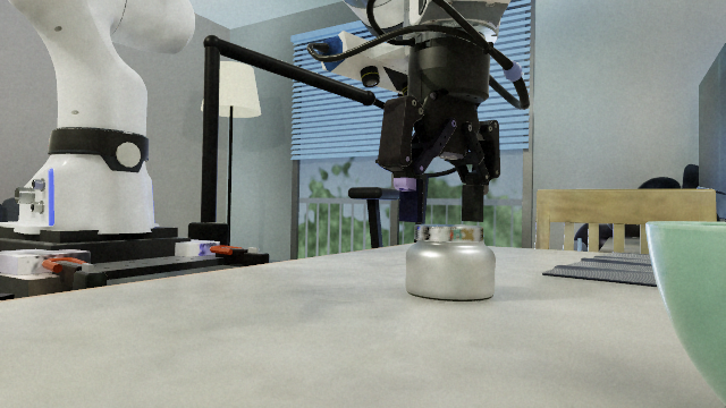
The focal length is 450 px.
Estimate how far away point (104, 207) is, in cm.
60.1
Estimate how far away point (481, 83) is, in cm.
39.9
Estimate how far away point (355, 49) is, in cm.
36.1
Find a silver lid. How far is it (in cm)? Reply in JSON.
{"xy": [422, 234], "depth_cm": 40.7}
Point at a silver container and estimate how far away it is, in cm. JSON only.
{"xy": [469, 279], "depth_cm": 38.4}
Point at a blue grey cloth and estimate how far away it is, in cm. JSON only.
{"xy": [598, 265], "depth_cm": 65.2}
